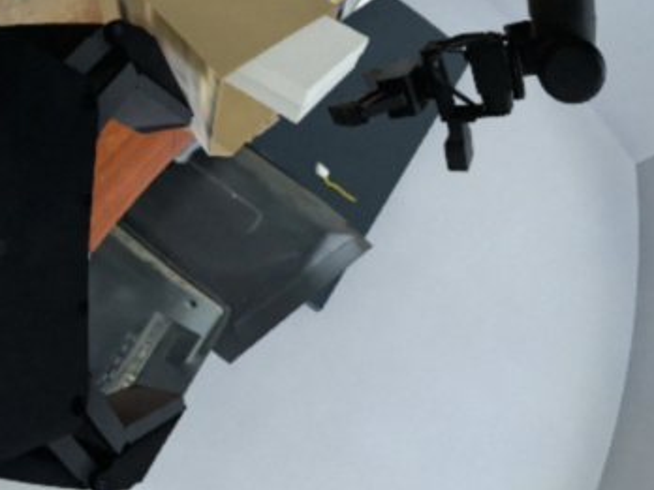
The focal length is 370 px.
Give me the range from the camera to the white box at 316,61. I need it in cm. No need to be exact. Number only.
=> 21
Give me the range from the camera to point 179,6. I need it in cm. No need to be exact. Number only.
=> 18
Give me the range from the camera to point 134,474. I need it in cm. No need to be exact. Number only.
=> 9
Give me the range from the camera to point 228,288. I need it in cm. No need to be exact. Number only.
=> 57
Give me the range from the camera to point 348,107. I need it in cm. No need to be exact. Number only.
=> 40
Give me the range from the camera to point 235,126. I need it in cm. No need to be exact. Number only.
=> 34
